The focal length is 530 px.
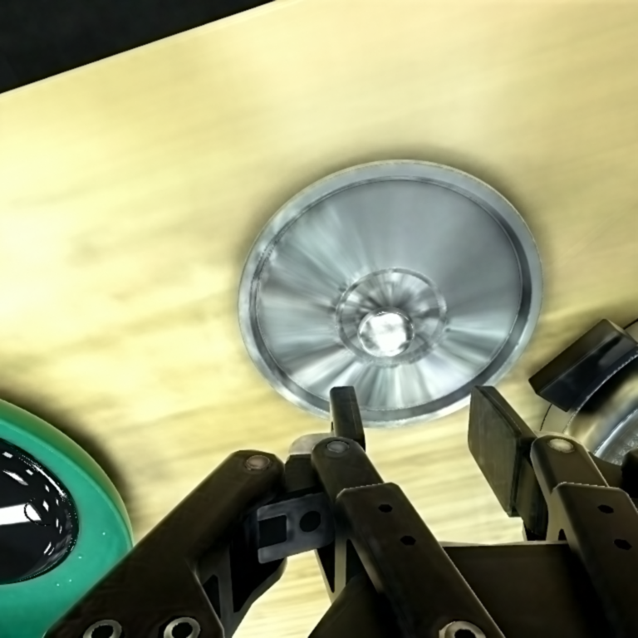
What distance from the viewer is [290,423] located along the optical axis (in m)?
0.25

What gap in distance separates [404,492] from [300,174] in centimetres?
17.1

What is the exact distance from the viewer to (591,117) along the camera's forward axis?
18.1cm

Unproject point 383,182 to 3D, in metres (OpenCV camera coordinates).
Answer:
(0.023, -0.048, 0.187)

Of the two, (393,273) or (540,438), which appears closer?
(540,438)

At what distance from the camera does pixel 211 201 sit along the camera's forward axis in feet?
0.63

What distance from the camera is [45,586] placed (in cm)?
30.2

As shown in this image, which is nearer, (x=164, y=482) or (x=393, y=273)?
(x=393, y=273)

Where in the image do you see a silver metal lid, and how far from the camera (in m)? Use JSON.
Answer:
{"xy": [394, 309], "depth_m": 0.200}

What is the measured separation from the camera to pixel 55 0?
0.79 metres

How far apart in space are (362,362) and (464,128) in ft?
0.31

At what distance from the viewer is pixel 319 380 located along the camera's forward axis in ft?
0.75

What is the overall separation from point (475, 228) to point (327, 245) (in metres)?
0.05

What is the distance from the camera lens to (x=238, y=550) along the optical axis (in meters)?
0.12

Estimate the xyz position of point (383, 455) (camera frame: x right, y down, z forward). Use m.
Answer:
(0.031, 0.067, 0.259)

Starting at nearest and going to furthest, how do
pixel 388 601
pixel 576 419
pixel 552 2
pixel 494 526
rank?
1. pixel 388 601
2. pixel 552 2
3. pixel 576 419
4. pixel 494 526

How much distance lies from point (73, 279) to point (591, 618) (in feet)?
0.65

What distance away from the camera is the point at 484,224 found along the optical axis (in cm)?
19.5
